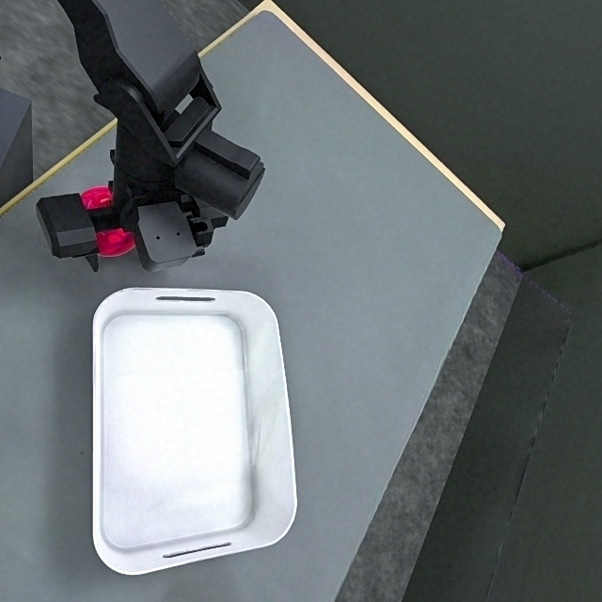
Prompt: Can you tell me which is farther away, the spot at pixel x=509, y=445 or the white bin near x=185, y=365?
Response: the spot at pixel x=509, y=445

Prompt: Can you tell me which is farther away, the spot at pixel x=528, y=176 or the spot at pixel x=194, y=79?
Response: the spot at pixel x=528, y=176

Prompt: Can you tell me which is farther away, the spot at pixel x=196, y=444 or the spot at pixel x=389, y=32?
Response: the spot at pixel x=389, y=32

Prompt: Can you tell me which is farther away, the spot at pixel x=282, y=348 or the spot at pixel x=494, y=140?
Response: the spot at pixel x=494, y=140

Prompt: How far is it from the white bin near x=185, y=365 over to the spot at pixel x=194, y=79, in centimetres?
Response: 35.2 centimeters

